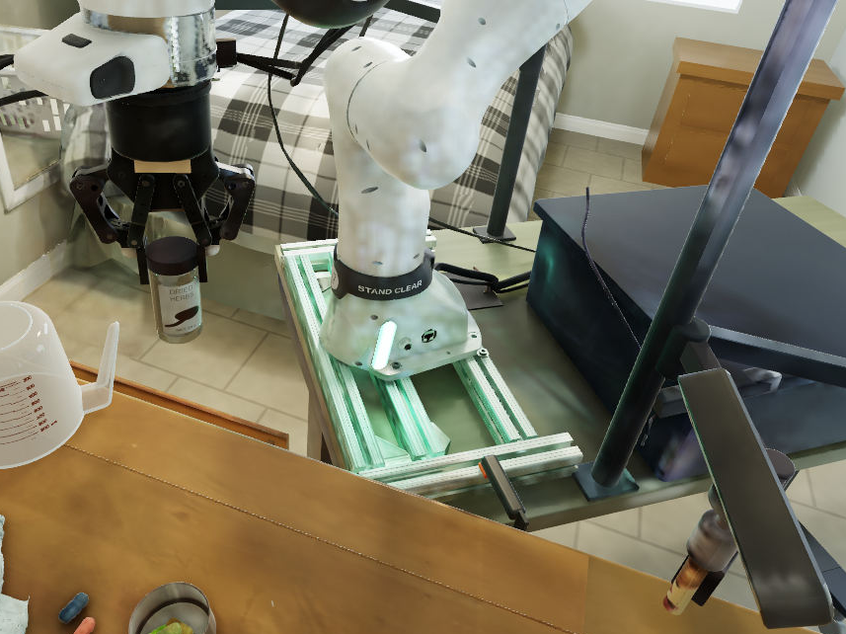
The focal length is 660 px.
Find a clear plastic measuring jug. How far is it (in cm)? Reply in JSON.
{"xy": [16, 415], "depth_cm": 61.6}
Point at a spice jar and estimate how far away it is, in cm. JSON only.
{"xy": [182, 323], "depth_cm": 57.3}
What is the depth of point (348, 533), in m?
0.609
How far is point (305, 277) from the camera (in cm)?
105.1
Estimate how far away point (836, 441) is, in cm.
86.7
